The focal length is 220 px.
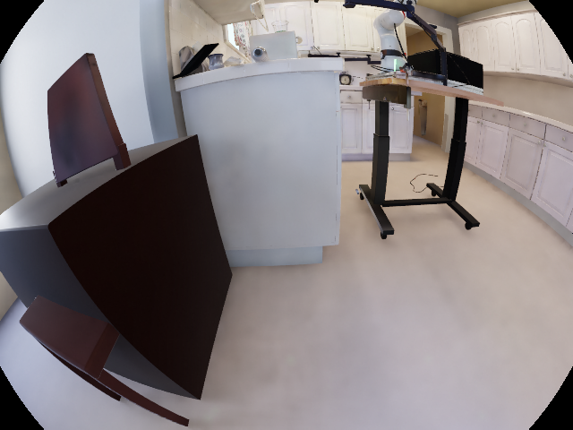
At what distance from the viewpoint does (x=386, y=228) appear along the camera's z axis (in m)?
1.144

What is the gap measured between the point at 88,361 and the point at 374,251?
1227 mm

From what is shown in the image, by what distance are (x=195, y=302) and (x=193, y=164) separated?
18.17 inches

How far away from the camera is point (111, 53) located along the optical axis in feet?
1.819

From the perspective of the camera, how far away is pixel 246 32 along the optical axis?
1.659m

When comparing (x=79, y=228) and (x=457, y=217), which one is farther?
(x=457, y=217)

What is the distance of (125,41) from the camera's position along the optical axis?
0.540 meters

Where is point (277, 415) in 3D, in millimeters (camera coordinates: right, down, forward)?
(-26, 605, 483)

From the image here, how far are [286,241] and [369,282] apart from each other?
43.3 centimetres

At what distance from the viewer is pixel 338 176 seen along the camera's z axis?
867 mm

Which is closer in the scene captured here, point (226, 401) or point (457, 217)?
point (226, 401)

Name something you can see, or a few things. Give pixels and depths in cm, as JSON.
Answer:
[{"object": "cupboard door", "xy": [329, 16], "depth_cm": 192.8}, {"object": "white cabinet", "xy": [337, 134], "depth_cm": 78.6}]

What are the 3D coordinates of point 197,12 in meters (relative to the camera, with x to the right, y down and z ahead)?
(-0.450, -1.024, 0.729)

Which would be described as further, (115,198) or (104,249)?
(115,198)

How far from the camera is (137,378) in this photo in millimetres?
489

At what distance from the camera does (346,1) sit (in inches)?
17.42

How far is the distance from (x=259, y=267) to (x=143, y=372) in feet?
2.466

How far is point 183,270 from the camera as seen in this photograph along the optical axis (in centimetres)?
60.0
